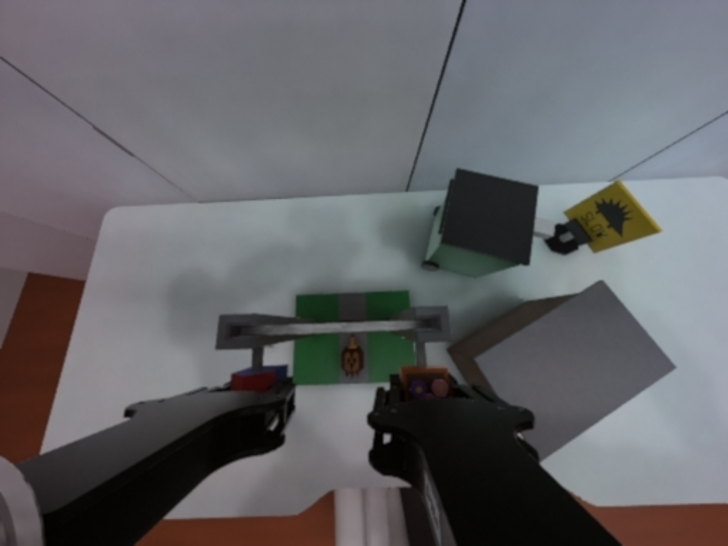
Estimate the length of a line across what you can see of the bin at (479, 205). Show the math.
Actual size ≈ 14.2 cm
Edge pixels: (480, 277), (503, 177)
Size in the image = √((503 - 480)² + (277 - 177)²) = 103 px
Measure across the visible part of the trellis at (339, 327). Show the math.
Actual size ≈ 14.9 cm
Edge pixels: (240, 331), (430, 324)
Size in the image = √((430 - 240)² + (331 - 324)²) = 190 px
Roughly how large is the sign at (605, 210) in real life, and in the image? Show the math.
Actual size ≈ 8.1 cm
Edge pixels: (595, 192), (625, 243)
Size in the image = √((625 - 595)² + (243 - 192)²) = 59 px
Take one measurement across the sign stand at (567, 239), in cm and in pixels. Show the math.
Actual size ≈ 5.5 cm
Edge pixels: (559, 223), (574, 251)
Size in the image = √((574 - 559)² + (251 - 223)²) = 32 px
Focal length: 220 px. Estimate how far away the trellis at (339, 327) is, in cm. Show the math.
Distance = focal length × actual size / size in the image = 220 × 14.9 / 190 = 17.3 cm
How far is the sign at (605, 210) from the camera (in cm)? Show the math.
Distance = focal length × actual size / size in the image = 220 × 8.1 / 59 = 30.2 cm
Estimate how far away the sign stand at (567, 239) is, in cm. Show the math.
Distance = focal length × actual size / size in the image = 220 × 5.5 / 32 = 37.8 cm
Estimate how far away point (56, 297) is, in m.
1.151
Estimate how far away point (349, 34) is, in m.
0.184
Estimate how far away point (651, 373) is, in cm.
22.1
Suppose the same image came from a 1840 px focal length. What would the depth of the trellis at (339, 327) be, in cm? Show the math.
Distance = focal length × actual size / size in the image = 1840 × 14.9 / 190 = 144.3 cm
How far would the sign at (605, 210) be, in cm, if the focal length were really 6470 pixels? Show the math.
Distance = focal length × actual size / size in the image = 6470 × 8.1 / 59 = 888.3 cm
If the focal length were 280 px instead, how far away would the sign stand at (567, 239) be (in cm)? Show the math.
Distance = focal length × actual size / size in the image = 280 × 5.5 / 32 = 48.1 cm
